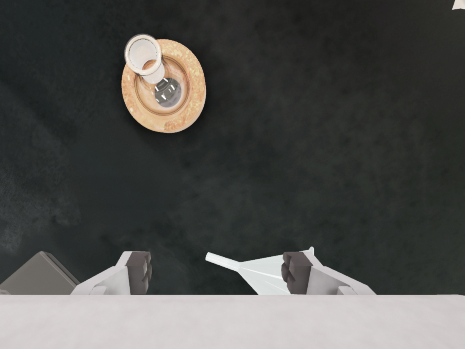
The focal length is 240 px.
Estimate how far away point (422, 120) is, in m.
0.243
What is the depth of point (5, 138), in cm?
27.1
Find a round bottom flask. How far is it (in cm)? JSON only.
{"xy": [162, 72], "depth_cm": 17.5}
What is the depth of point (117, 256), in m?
0.302
